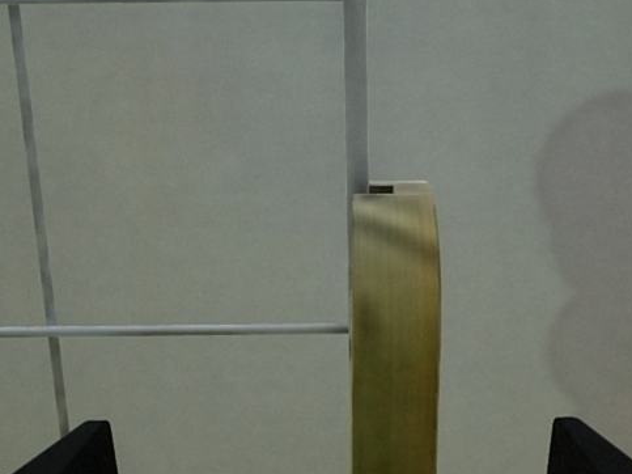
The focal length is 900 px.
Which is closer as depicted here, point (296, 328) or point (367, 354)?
point (367, 354)

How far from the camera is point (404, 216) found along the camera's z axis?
0.125 meters

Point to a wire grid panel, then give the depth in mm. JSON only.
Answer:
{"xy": [360, 177], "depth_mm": 133}

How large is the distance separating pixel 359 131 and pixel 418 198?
0.013m

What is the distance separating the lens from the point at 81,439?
10.5 cm

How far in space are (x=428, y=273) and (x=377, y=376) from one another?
0.61 inches

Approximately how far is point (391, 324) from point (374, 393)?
0.010m

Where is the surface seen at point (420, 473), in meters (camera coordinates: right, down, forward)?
(0.015, 0.033, 0.125)

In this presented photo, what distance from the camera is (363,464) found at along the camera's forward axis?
12.4 centimetres

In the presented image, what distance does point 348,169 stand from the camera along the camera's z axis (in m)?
0.133

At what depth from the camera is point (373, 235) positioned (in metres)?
0.123

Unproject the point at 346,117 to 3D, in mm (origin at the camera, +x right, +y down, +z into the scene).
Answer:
(4, -18, 131)

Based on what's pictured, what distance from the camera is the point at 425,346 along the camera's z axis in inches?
4.69

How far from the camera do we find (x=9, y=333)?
5.68 inches

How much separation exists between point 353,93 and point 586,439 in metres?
0.057

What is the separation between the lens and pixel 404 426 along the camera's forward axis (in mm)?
123
